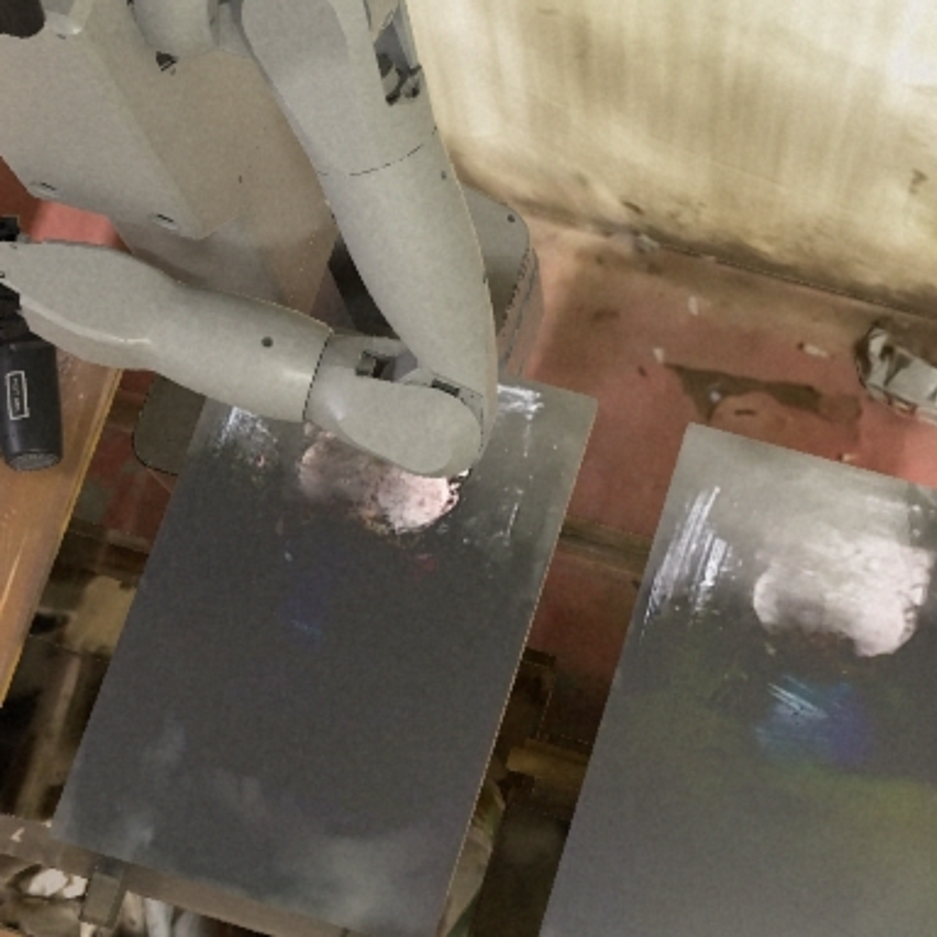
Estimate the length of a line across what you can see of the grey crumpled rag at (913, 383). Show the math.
Physical span ≈ 10.5 cm
Endpoints: (893, 412), (929, 361)
Span in pixels = sqrt((929 - 893)^2 + (412 - 361)^2) = 62 px
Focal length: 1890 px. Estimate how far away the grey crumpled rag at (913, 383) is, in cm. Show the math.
Depth = focal length * physical span / span in pixels = 1890 * 10.5 / 62 = 320.1 cm
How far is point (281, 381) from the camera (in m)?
1.756
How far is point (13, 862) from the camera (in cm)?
236.0
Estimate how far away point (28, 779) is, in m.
2.296
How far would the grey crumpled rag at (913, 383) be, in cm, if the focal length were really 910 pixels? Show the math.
Depth = focal length * physical span / span in pixels = 910 * 10.5 / 62 = 154.1 cm
